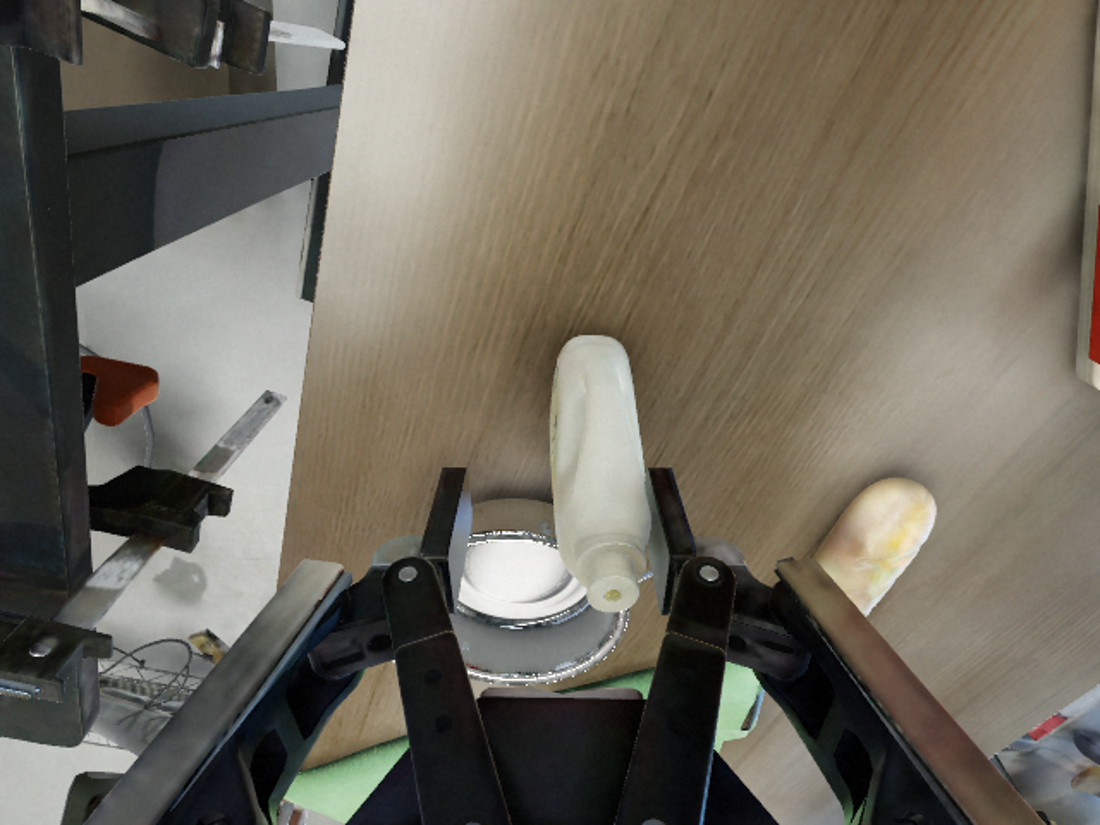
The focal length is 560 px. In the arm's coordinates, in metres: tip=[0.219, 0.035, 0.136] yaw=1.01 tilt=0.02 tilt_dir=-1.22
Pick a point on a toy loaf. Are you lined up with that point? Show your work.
Toy loaf: pixel (861, 550)
Going straight down, the gripper lands at: (556, 396)
Gap right in the picture ≈ 0.129 m
Gap up in the picture ≈ -0.063 m
Picture right, in the arm's axes = (cos(yaw), sin(yaw)) = (cos(1.01), sin(1.01)) = (0.532, 0.847)
Picture up, in the arm's axes = (-sin(yaw), cos(yaw)) = (-0.847, 0.532)
Move = gap right · picture right + gap up · picture up = 0.129 · (0.532, 0.847) + (-0.063) · (-0.847, 0.532) = (0.122, 0.076) m
Target = tip + move = (0.219, 0.035) + (0.122, 0.076) = (0.341, 0.111) m
Length of the move = √(0.122² + 0.076²) = 0.144 m
Lined up (within 0.02 m)? 0.144 ≥ 0.02, so no
